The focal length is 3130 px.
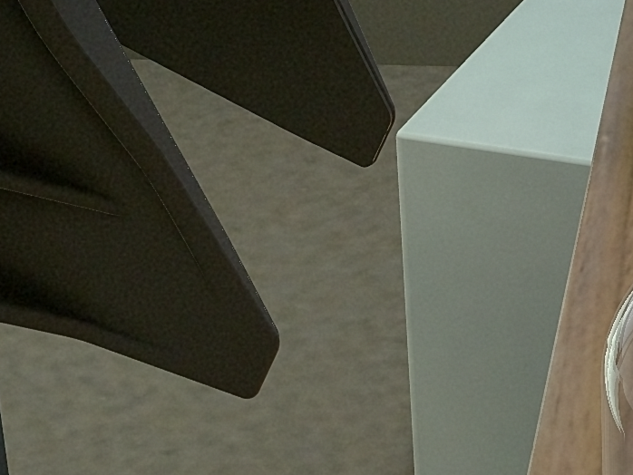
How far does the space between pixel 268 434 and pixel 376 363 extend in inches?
4.71

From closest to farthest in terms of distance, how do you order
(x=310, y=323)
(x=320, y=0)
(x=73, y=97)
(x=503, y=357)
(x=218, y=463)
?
(x=73, y=97) < (x=320, y=0) < (x=503, y=357) < (x=218, y=463) < (x=310, y=323)

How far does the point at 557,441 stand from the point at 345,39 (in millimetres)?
232

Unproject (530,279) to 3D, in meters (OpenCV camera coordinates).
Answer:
(0.139, 0.027, 2.035)

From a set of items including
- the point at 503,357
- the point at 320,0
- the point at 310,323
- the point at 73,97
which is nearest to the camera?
the point at 73,97

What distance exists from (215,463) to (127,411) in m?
0.101

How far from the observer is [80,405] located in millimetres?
2345

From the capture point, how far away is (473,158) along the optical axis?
200.5 centimetres

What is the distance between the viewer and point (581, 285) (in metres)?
0.799

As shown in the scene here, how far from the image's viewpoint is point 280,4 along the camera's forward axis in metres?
0.530

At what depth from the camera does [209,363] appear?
47.3cm

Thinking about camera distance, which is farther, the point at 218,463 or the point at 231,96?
the point at 218,463

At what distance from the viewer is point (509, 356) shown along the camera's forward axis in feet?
6.802

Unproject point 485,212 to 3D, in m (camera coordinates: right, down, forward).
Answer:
(0.109, -0.016, 2.022)

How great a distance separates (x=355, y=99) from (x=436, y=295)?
1.540 meters

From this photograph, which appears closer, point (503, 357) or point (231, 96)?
point (231, 96)

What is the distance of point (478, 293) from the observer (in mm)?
2057

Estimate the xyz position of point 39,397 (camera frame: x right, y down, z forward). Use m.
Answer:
(-0.208, 0.120, 2.358)

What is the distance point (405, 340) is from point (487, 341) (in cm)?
32.4

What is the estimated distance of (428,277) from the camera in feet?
6.780

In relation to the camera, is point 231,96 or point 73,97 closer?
point 73,97

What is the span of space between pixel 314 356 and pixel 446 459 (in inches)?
10.55

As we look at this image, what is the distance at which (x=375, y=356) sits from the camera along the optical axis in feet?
7.801
